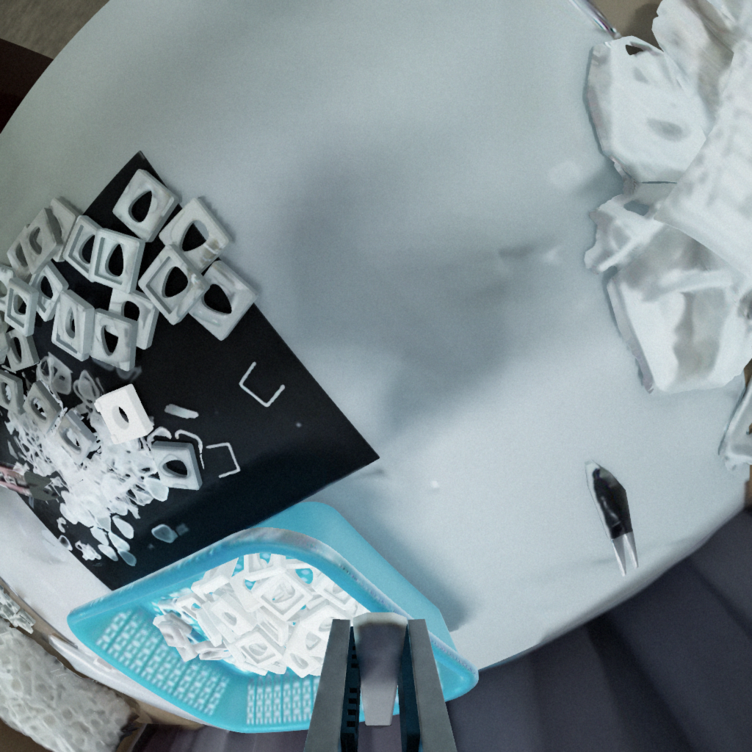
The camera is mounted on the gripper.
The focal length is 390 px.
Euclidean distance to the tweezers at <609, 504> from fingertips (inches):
7.8
